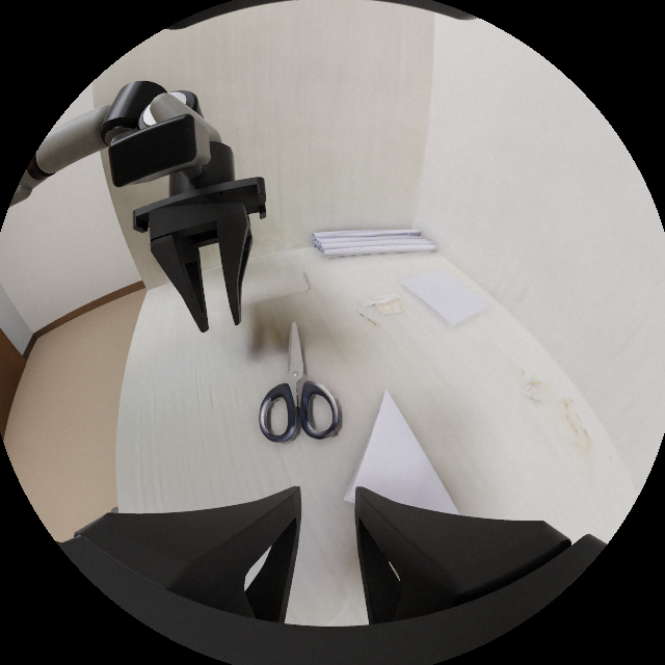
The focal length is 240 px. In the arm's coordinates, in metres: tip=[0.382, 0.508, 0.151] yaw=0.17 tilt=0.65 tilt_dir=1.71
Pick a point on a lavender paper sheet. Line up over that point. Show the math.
Lavender paper sheet: at (449, 298)
Going straight down, the gripper lands at: (327, 505)
Offset right in the picture ~ 0.162 m
Offset up in the picture ~ 0.231 m
Picture right, in the arm's axes = (cos(yaw), sin(yaw)) = (cos(0.17), sin(0.17)) = (0.986, 0.169)
Picture up, in the arm's axes = (-sin(yaw), cos(yaw)) = (-0.169, 0.986)
Move = offset right * picture right + offset up * picture up = 0.162 * (0.986, 0.169) + 0.231 * (-0.169, 0.986) = (0.121, 0.255) m
Goal = tip + move = (0.382, 0.508) + (0.121, 0.255) = (0.503, 0.763) m
Distance to move = sqrt(0.121**2 + 0.255**2) = 0.282 m
Lined up before the move (within 0.02 m)? 0.282 >= 0.02, so no
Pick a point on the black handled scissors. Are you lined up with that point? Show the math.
Black handled scissors: at (296, 375)
Going straight down, the gripper lands at: (327, 505)
Offset right in the picture ~ -0.027 m
Offset up in the picture ~ 0.107 m
Picture right, in the arm's axes = (cos(yaw), sin(yaw)) = (cos(0.17), sin(0.17)) = (0.986, 0.169)
Picture up, in the arm's axes = (-sin(yaw), cos(yaw)) = (-0.169, 0.986)
Move = offset right * picture right + offset up * picture up = -0.027 * (0.986, 0.169) + 0.107 * (-0.169, 0.986) = (-0.045, 0.101) m
Goal = tip + move = (0.382, 0.508) + (-0.045, 0.101) = (0.337, 0.609) m
Distance to move = sqrt((-0.045)**2 + 0.101**2) = 0.111 m
Lined up (within 0.02 m)? 0.111 >= 0.02, so no
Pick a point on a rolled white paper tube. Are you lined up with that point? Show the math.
Rolled white paper tube: at (347, 250)
Going straight down, the gripper lands at: (327, 505)
Offset right in the picture ~ 0.027 m
Offset up in the picture ~ 0.330 m
Picture right, in the arm's axes = (cos(yaw), sin(yaw)) = (cos(0.17), sin(0.17)) = (0.986, 0.169)
Picture up, in the arm's axes = (-sin(yaw), cos(yaw)) = (-0.169, 0.986)
Move = offset right * picture right + offset up * picture up = 0.027 * (0.986, 0.169) + 0.330 * (-0.169, 0.986) = (-0.029, 0.330) m
Goal = tip + move = (0.382, 0.508) + (-0.029, 0.330) = (0.353, 0.838) m
Distance to move = sqrt((-0.029)**2 + 0.330**2) = 0.331 m
Lined up (within 0.02 m)? 0.331 >= 0.02, so no
